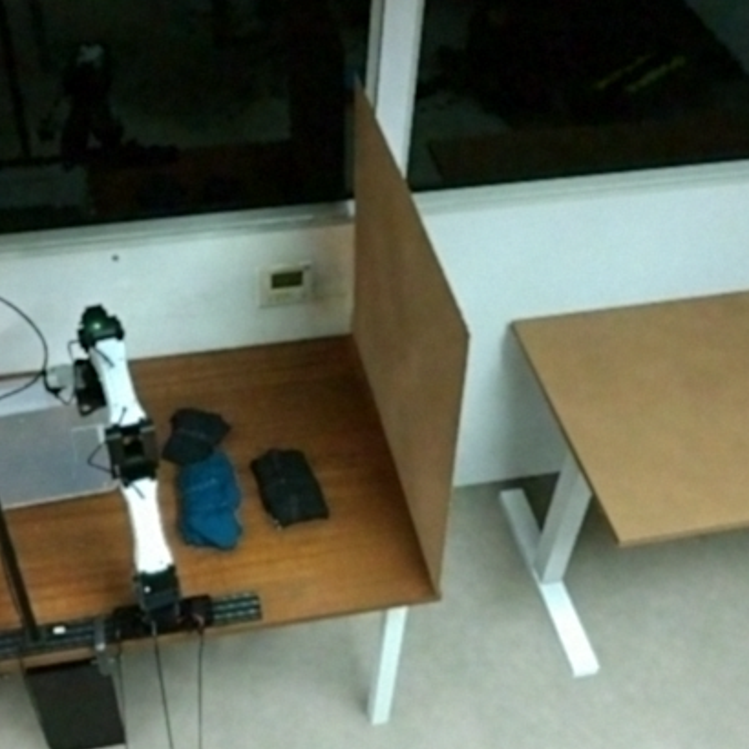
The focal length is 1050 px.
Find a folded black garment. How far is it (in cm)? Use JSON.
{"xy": [300, 490], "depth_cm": 232.5}
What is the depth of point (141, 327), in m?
2.600
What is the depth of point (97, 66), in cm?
214.3
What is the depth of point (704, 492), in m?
2.409
